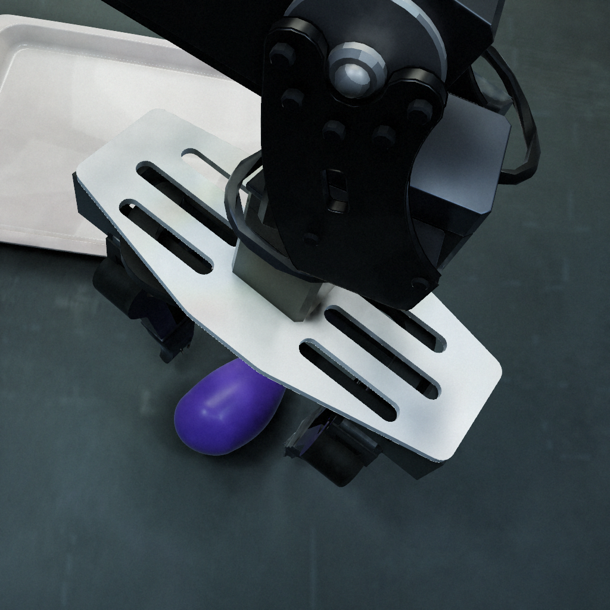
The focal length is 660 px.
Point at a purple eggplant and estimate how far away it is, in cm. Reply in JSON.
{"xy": [220, 417], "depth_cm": 27.9}
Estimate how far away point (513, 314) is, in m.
0.373
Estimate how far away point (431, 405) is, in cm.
20.3
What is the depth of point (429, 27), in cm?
9.1
